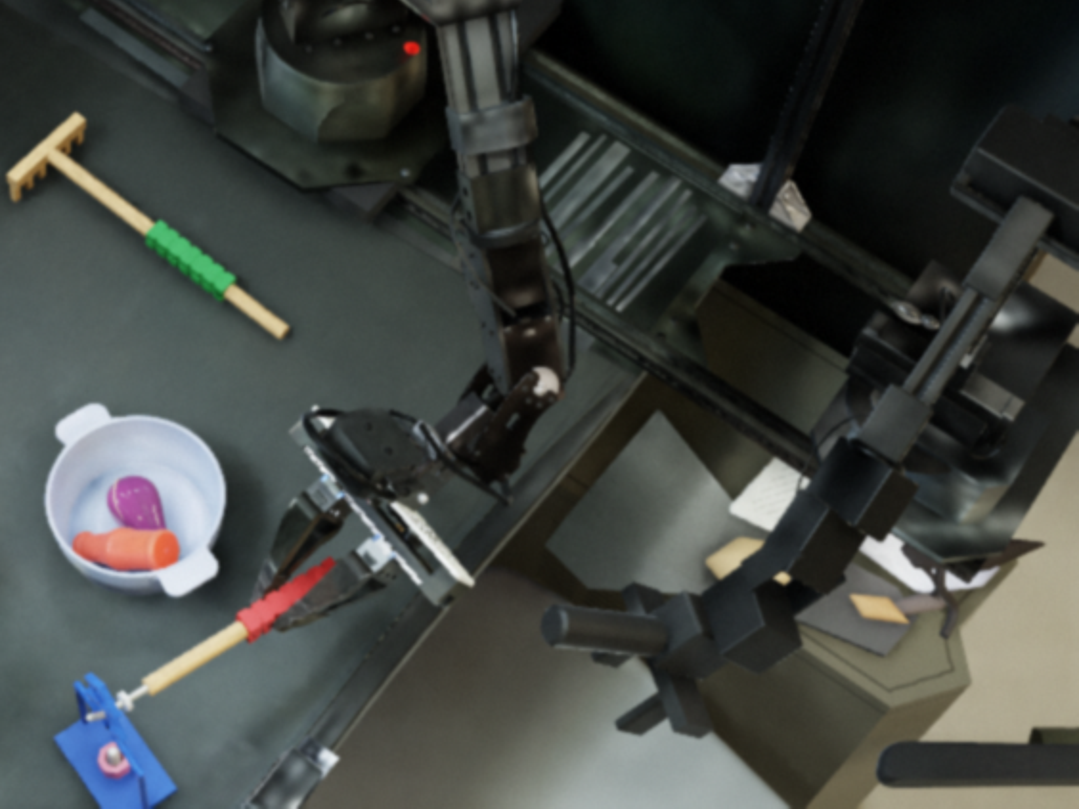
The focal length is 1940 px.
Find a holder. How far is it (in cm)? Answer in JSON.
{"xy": [152, 788], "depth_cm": 125.7}
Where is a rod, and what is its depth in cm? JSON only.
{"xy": [255, 622], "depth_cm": 123.0}
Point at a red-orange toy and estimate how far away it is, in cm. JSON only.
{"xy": [148, 547], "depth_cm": 128.0}
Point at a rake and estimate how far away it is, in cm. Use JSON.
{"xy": [209, 274], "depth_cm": 143.8}
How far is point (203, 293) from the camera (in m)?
1.45
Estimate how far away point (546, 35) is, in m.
1.69
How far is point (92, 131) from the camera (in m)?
1.52
